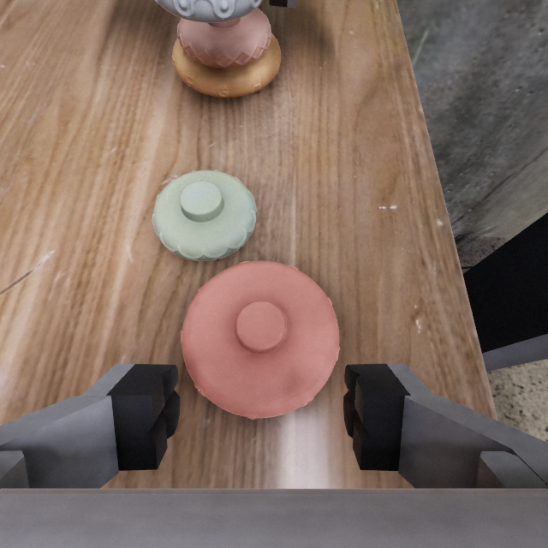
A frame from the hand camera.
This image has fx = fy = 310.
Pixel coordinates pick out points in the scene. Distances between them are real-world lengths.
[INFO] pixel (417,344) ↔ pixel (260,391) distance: 0.095 m.
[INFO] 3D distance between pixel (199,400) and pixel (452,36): 0.793 m.
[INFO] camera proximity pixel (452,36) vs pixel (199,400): Pixel (199,400).
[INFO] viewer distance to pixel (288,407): 0.152 m.
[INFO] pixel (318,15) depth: 0.319 m.
